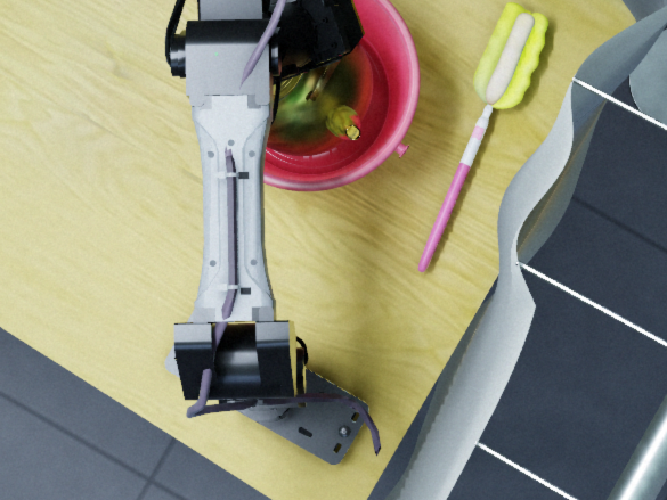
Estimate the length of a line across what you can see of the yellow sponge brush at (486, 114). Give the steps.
Actual size ≈ 27.6 cm
Endpoints: (421, 272), (530, 12)
Size in the image = sqrt((530 - 421)^2 + (272 - 12)^2) = 282 px
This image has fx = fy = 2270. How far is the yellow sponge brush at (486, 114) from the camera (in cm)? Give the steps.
Distance = focal length * actual size / size in the image = 2270 * 27.6 / 282 = 222.2 cm
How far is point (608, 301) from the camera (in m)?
3.002
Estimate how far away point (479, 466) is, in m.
2.985
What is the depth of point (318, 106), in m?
2.045
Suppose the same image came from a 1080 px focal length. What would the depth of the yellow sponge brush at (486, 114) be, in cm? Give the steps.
Distance = focal length * actual size / size in the image = 1080 * 27.6 / 282 = 105.7 cm
